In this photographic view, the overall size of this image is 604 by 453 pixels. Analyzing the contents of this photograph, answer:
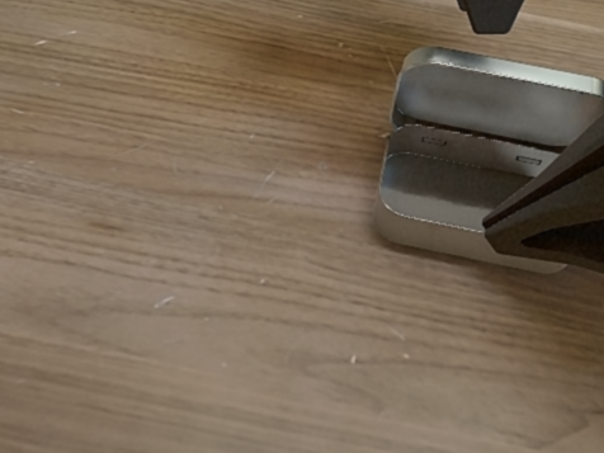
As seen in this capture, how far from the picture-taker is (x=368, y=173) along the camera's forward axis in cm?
36.7

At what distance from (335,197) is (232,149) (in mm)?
58

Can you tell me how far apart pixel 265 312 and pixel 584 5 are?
305mm

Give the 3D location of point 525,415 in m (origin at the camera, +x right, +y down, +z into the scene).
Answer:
(0.090, 0.075, 0.297)

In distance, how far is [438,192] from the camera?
1.188 ft

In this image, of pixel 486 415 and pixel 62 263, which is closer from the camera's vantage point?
pixel 486 415

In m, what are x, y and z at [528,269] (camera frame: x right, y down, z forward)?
(0.104, 0.020, 0.337)

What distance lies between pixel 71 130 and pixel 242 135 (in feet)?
0.279

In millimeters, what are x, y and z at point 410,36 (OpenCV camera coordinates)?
(65, -114, 433)

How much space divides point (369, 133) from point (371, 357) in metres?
0.127

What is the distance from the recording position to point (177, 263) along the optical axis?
0.329 metres

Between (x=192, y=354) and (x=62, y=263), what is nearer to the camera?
(x=192, y=354)

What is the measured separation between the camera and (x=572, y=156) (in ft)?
0.944

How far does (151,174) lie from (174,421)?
124mm

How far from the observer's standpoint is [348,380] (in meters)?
0.301

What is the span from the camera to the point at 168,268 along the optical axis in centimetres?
32.7

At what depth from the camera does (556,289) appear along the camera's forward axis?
333 mm

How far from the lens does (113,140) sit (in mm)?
369

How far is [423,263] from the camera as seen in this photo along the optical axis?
33.7cm

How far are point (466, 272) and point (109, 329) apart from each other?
0.517 ft

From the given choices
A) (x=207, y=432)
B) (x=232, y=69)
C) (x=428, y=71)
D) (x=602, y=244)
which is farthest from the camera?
(x=232, y=69)

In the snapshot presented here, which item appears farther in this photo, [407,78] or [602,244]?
[407,78]

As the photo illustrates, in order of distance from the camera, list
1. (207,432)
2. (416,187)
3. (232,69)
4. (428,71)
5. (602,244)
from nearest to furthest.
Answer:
(207,432), (602,244), (428,71), (416,187), (232,69)
